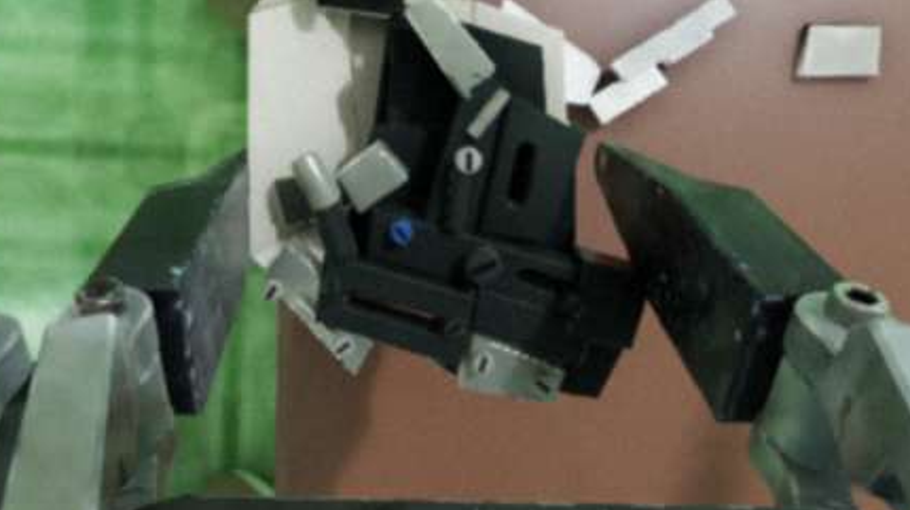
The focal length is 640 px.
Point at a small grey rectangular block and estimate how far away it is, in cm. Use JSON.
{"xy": [817, 51], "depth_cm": 19.0}
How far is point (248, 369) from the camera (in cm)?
36.9
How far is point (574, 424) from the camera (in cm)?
20.0
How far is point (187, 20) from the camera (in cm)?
36.0
